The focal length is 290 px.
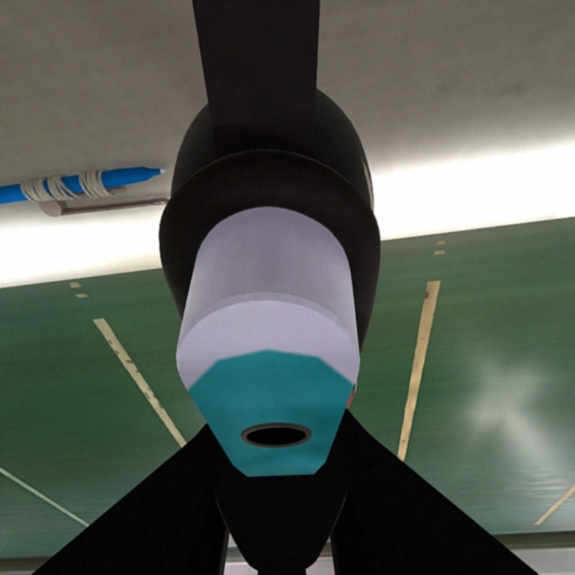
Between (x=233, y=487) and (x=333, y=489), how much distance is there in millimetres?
27

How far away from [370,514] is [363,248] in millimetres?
47

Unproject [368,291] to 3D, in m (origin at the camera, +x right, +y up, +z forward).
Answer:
(0.019, -0.001, 0.068)

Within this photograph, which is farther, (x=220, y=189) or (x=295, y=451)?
(x=295, y=451)

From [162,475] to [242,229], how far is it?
56mm

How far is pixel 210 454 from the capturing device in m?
0.068

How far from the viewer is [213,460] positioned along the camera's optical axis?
0.220 feet

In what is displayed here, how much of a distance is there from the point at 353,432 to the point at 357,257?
4.8 centimetres

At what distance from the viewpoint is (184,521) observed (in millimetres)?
50

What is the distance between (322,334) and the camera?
3.1cm

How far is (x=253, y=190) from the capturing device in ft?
0.117

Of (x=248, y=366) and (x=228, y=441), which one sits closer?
(x=248, y=366)

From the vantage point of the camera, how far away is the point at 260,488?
3.15 inches

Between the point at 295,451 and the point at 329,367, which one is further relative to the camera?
the point at 295,451

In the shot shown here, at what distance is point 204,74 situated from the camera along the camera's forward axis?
1.40 inches

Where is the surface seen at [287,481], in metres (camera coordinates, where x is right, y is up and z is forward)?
(0.000, -0.055, 0.082)

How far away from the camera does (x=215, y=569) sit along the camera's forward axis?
76 millimetres
